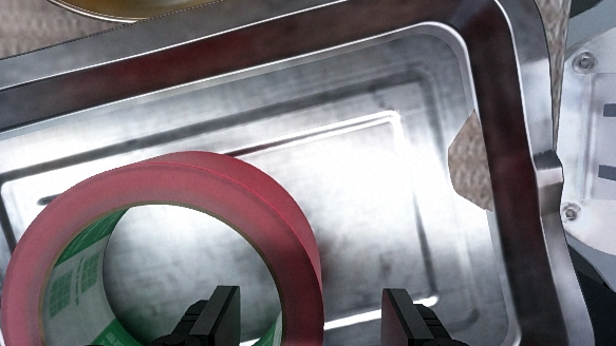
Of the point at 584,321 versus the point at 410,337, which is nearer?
the point at 410,337

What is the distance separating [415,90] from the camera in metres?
0.179

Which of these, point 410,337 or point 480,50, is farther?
point 480,50

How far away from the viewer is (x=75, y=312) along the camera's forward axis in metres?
0.165

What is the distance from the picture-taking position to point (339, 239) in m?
0.188

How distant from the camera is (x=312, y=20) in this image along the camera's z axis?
0.167 m

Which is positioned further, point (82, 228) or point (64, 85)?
point (64, 85)

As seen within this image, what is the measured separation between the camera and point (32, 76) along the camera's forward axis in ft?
0.544

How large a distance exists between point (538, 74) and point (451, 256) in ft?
0.252

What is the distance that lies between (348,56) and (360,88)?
13 mm

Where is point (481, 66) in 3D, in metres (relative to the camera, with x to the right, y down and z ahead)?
(0.066, -0.040, 0.175)

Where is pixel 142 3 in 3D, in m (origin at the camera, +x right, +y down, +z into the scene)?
(-0.062, -0.063, 0.171)

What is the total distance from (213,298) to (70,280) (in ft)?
0.195

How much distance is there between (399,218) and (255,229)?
0.229 feet

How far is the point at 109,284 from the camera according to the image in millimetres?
190

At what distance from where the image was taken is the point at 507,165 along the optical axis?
177 mm

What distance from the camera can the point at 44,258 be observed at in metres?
0.143
